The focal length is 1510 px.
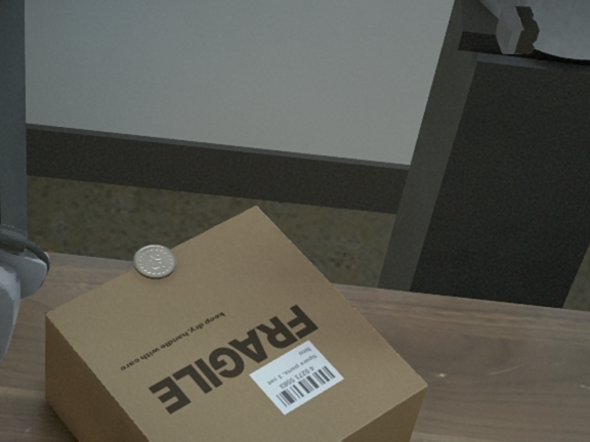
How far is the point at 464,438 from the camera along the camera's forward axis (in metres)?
0.906

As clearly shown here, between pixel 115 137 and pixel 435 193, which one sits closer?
pixel 435 193

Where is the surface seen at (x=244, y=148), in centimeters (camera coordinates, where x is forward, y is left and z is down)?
(210.1, 7.1, -10.1)

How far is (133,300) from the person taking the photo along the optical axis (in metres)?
0.837

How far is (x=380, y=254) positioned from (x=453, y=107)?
3.040ft

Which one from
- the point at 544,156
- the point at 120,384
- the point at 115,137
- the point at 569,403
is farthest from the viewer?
the point at 115,137

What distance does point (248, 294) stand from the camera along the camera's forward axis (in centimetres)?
85.0

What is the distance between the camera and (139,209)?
2.131 meters

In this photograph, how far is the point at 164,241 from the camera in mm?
2098

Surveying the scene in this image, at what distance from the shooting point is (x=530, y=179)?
1227 mm

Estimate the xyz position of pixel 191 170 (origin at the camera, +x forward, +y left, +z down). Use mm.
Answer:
(2128, 146, -71)

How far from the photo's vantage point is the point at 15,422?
2.869 feet

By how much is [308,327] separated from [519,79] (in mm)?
383

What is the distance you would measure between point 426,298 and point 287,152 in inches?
45.14

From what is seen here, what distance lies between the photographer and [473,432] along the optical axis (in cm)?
90.9

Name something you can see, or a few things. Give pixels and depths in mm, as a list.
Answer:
- silver coin (145, 265): 851 mm

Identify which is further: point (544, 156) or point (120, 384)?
point (544, 156)

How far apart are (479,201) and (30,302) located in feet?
1.487
